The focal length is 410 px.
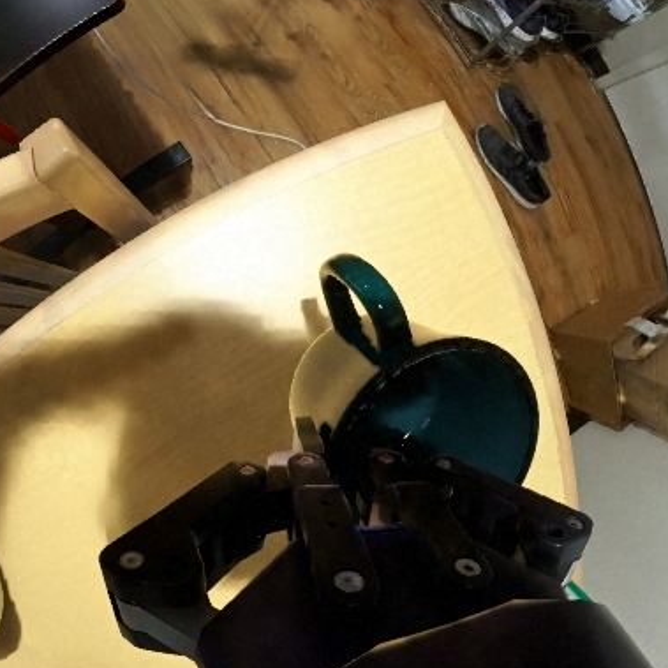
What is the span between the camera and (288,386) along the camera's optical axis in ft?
1.02

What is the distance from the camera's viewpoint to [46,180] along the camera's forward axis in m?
0.18

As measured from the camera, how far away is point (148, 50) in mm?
931

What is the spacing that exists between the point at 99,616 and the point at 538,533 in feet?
1.39

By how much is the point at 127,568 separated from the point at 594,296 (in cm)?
159.4

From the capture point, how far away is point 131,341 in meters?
0.28

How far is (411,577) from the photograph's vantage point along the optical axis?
76 millimetres

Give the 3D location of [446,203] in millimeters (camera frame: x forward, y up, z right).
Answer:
(325, 109, 95)

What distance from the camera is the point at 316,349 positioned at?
0.684 ft

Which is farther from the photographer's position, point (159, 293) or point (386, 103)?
point (386, 103)

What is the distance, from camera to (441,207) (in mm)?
325

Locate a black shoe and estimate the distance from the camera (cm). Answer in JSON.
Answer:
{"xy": [510, 173], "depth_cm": 112.1}

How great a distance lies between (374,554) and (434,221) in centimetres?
28.9

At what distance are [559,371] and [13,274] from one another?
1.47 meters

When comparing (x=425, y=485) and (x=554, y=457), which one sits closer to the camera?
(x=425, y=485)

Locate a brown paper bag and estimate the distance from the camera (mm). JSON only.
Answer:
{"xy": [663, 369], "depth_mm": 945}

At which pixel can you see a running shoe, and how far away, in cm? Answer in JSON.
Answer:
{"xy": [497, 6], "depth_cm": 86.7}

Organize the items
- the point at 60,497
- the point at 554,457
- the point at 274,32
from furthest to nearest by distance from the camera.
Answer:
1. the point at 274,32
2. the point at 554,457
3. the point at 60,497

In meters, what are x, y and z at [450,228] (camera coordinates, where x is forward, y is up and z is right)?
(0.328, 0.089, 0.097)

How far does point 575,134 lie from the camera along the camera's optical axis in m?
1.23
